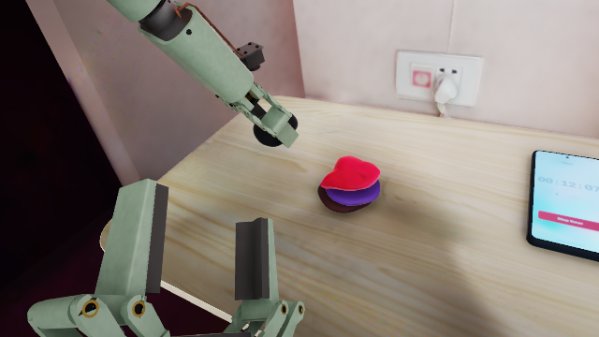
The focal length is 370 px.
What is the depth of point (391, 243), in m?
0.408
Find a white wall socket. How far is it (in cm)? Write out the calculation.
Location: (422, 80)
Edges: (396, 75), (479, 81)
Size in pixels = √((479 − 396)² + (81 − 75)²) = 83 px
Actual size ≈ 12.0 cm
Distance = focal length × actual size / size in pixels = 370 × 12.0 / 83 = 53.5 cm
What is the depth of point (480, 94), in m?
0.546
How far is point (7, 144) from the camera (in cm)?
123.0
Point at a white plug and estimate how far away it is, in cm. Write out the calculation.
Location: (446, 87)
Edges: (435, 100), (453, 82)
Size in pixels = √((453 − 435)² + (100 − 82)²) = 25 px
Actual size ≈ 3.6 cm
Distance = focal length × actual size / size in pixels = 370 × 3.6 / 25 = 53.3 cm
